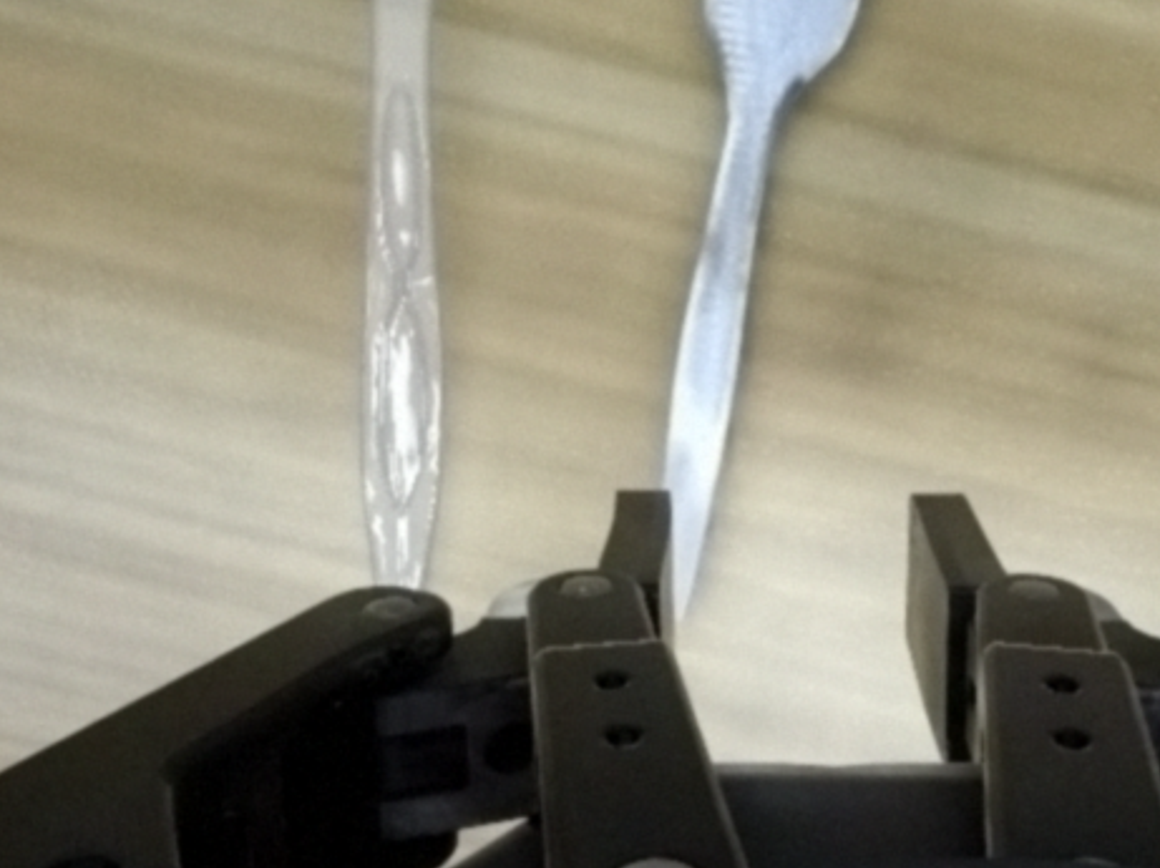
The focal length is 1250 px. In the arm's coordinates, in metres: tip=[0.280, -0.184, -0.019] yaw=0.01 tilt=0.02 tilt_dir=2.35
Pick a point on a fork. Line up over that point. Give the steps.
Fork: pixel (773, 44)
Going straight down, the gripper lands at: (776, 452)
Gap right in the image ≈ -0.001 m
Gap up in the image ≈ 0.074 m
Image right, in the arm's axes = (cos(yaw), sin(yaw)) = (cos(0.01), sin(0.01)) = (1.000, 0.010)
Image up, in the arm's axes = (-sin(yaw), cos(yaw)) = (-0.010, 1.000)
Move = gap right × image right + gap up × image up = -0.001 × (1.000, 0.010) + 0.074 × (-0.010, 1.000) = (-0.002, 0.074) m
Target = tip + move = (0.280, -0.184) + (-0.002, 0.074) = (0.278, -0.110) m
Distance to move = √((-0.002)² + 0.074²) = 0.074 m
Already lined up (within 0.02 m)? 0.074 ≥ 0.02, so no
